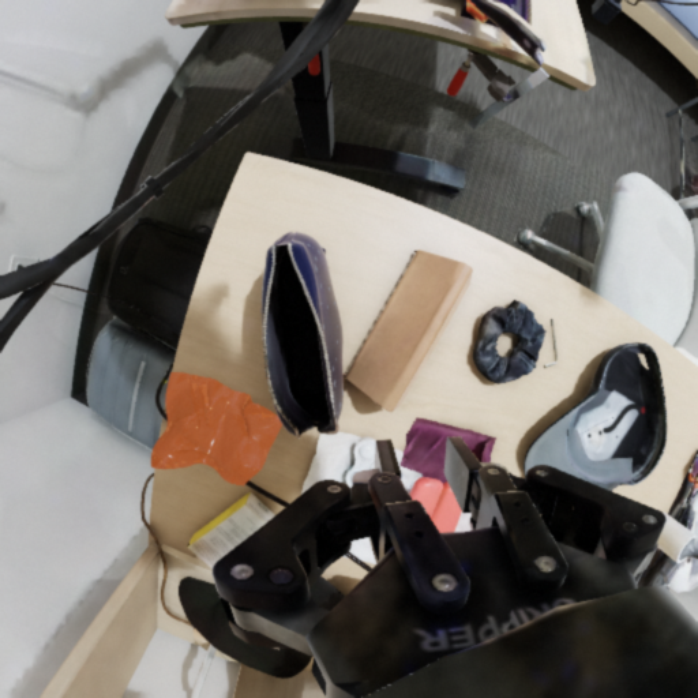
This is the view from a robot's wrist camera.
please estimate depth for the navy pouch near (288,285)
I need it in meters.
0.356 m from the camera.
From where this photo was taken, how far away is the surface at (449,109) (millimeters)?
1047 mm, roughly.
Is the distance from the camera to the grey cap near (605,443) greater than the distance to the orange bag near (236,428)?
yes
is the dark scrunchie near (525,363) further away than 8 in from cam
yes
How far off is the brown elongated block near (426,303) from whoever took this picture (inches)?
Around 12.8 in.
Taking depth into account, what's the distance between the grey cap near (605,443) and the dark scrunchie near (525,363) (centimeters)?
Roughly 22.4 cm.
